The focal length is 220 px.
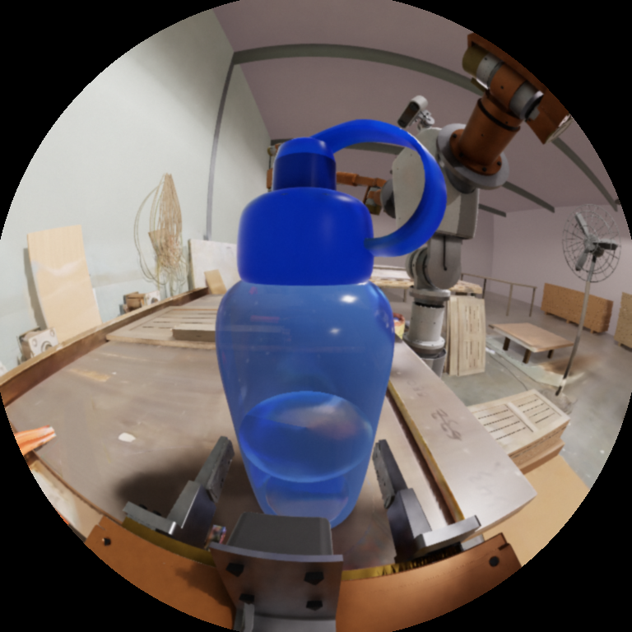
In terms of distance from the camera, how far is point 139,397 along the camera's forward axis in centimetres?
27.7

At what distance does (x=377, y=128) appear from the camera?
0.202 feet

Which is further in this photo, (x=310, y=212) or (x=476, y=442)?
(x=476, y=442)

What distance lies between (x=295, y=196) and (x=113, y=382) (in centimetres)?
48.0

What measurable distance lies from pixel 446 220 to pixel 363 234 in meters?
0.469

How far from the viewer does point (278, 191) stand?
0.253ft

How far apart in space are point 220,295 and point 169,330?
0.650m

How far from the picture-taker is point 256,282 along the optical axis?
8.7cm

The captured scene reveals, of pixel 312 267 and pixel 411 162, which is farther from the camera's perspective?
pixel 411 162

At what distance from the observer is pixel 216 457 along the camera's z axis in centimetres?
9.7

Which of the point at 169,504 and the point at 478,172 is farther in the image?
the point at 478,172

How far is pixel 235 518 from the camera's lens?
131 mm

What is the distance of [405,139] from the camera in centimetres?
5.7

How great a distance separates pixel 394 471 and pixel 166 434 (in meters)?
0.277

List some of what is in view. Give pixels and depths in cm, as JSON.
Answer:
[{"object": "long wooden bar", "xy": [193, 332], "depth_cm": 48.0}, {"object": "blue water bottle", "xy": [337, 369], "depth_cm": 7.6}]

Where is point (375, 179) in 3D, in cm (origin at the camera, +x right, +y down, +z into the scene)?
(26.5, -60.5, 84.4)

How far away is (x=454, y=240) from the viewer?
477 millimetres

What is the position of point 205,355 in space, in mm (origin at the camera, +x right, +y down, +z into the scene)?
(-247, 89, 453)
